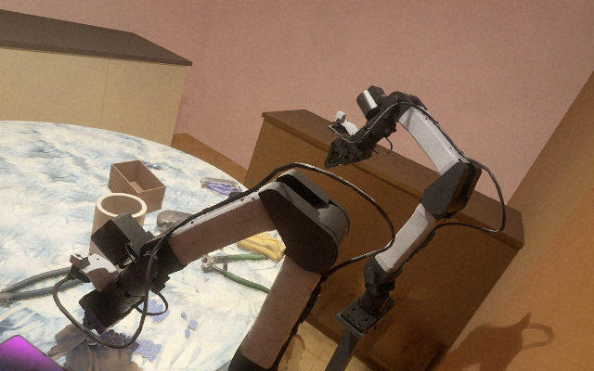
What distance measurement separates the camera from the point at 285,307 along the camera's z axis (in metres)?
0.519

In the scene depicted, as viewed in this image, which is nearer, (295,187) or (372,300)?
(295,187)

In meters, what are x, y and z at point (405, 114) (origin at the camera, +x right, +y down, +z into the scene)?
(0.255, -0.167, 0.876)

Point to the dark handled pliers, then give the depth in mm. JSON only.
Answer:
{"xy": [6, 291], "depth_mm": 698}

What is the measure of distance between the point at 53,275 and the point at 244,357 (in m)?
0.479

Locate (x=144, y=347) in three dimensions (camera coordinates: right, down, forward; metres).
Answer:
(-0.288, 0.305, 0.701)

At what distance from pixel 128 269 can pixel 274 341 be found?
0.261 m

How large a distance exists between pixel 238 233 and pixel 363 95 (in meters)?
0.611

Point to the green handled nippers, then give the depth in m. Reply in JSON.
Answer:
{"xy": [239, 280], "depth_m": 0.942}

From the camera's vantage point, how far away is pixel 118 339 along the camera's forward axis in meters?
0.699

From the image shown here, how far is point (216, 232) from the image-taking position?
0.518m

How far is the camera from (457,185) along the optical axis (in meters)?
0.769

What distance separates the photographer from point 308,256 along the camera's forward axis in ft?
1.506

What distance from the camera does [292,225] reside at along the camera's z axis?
1.485ft

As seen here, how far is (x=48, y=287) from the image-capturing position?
736 millimetres

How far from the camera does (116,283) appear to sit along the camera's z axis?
60.7cm

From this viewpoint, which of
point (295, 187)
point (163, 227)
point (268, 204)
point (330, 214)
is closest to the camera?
point (268, 204)

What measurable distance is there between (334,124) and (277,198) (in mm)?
608
